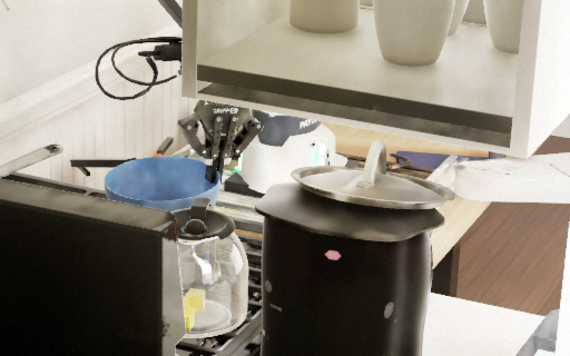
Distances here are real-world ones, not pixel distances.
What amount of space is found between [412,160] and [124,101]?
0.737 meters

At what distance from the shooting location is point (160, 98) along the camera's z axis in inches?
139.33

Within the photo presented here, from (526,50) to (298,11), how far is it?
0.354 m

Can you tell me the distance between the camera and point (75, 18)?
3.151 metres

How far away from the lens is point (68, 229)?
185.2 cm

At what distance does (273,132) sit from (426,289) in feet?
2.894

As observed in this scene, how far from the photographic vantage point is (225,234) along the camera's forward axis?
2063 millimetres

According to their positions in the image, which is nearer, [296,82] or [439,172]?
[296,82]

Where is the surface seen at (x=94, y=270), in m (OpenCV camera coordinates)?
(-0.226, 0.110, 1.856)

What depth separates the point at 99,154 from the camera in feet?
10.914

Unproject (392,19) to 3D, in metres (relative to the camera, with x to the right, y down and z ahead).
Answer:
(0.110, -0.163, 1.611)

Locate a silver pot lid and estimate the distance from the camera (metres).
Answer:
(327,184), 1.817 metres

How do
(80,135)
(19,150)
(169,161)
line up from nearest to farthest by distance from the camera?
(169,161) < (19,150) < (80,135)

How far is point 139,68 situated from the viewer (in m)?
3.407

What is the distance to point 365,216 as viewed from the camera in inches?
69.16

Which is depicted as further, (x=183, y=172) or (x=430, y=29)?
(x=183, y=172)

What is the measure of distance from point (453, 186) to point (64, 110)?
0.822 metres

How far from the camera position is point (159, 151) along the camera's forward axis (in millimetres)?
2859
